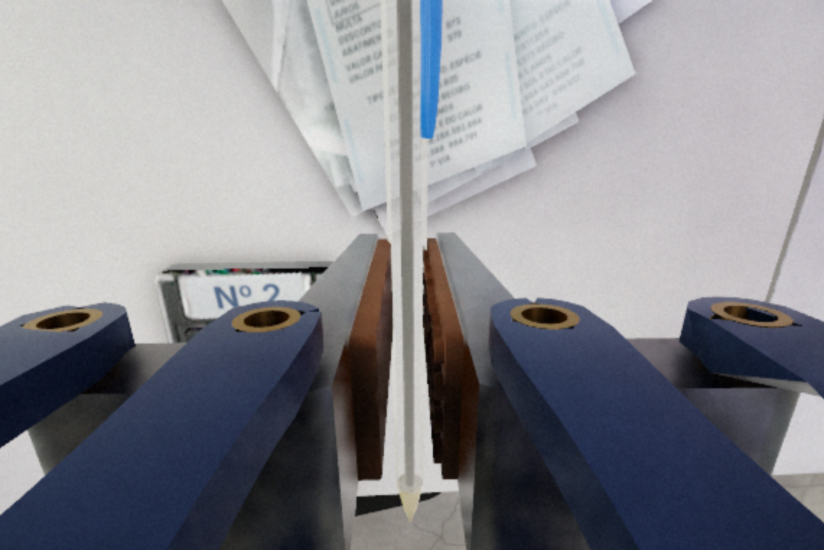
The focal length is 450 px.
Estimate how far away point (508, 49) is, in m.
0.188
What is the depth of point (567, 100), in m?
0.199
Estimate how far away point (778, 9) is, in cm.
20.5
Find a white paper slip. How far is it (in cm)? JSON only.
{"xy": [551, 84], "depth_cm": 19.6}
